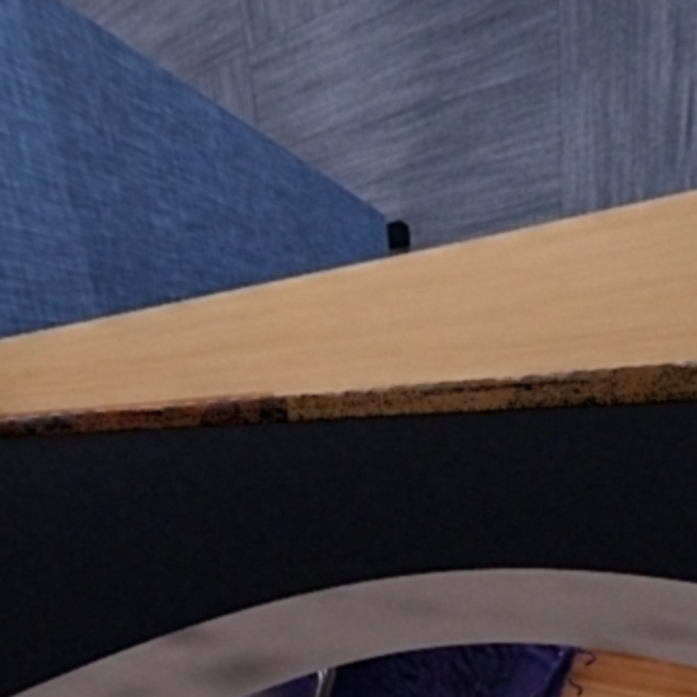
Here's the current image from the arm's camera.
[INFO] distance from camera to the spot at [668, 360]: 75 mm
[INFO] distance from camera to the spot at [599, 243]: 85 mm
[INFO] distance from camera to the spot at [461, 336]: 100 mm
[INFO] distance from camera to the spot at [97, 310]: 362 mm
